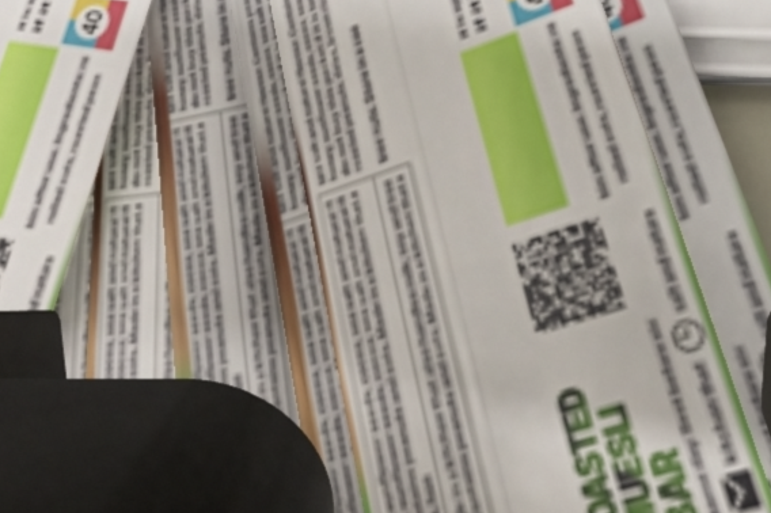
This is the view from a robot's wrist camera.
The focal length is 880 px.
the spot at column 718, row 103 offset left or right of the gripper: 3 in to the right.
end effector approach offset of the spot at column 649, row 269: 2 in.
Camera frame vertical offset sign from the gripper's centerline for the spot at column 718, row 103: Up.
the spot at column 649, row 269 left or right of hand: Right.
